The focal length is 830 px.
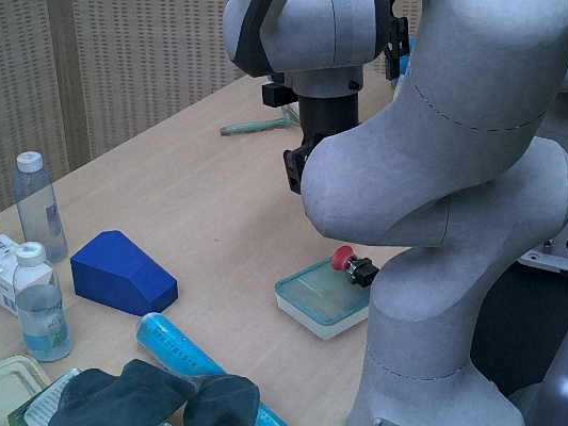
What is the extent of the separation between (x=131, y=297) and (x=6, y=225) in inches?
12.68

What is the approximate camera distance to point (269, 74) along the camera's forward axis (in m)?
0.903

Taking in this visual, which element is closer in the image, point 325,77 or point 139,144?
point 325,77

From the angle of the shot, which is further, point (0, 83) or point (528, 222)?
point (0, 83)

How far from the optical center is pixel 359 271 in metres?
1.125

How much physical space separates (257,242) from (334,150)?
1.861ft

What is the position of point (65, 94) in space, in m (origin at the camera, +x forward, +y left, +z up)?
(2.254, 0.590, 0.321)

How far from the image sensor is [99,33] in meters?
2.161

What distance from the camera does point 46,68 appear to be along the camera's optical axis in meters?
2.190

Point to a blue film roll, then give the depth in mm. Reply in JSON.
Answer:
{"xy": [157, 334], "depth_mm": 1040}

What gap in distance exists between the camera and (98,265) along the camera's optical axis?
3.698 ft

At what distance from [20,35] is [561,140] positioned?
57.31 inches

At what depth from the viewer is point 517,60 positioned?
51.8 centimetres

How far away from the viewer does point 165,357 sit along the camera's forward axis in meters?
1.021

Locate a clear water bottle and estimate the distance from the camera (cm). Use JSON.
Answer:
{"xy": [46, 228], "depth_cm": 120.2}

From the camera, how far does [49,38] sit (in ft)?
7.085

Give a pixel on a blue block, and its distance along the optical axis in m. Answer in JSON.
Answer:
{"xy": [138, 275], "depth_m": 1.116}

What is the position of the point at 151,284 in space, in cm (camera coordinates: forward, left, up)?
(112.4, 17.8, -9.7)

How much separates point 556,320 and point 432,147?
766 mm

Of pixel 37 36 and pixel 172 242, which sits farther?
pixel 37 36
